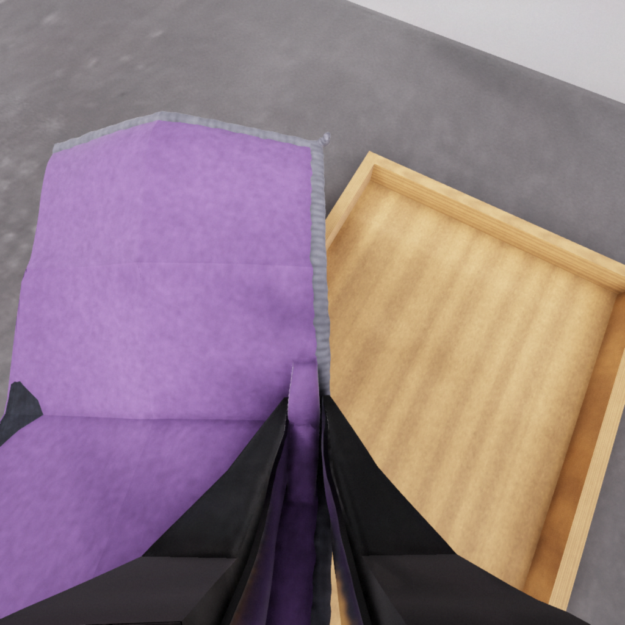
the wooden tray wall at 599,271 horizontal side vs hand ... right
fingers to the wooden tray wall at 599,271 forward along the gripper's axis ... 11 cm
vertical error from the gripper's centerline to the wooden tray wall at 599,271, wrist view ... up by 2 cm
